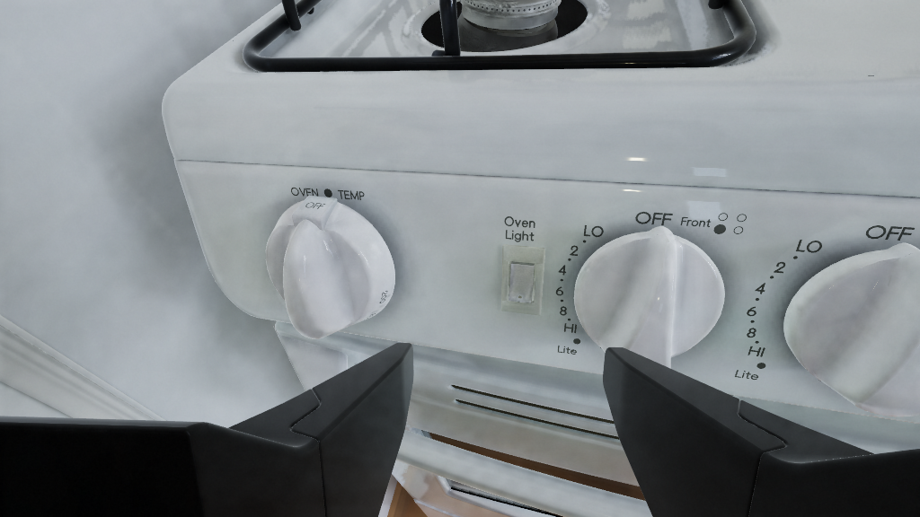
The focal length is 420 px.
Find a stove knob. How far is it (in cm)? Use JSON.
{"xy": [678, 298], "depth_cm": 14.7}
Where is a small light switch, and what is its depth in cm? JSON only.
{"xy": [519, 272], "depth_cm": 17.4}
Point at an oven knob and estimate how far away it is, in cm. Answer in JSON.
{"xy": [347, 280], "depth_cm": 17.7}
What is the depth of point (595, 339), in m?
0.17
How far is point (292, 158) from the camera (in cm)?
18.2
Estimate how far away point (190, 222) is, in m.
0.33
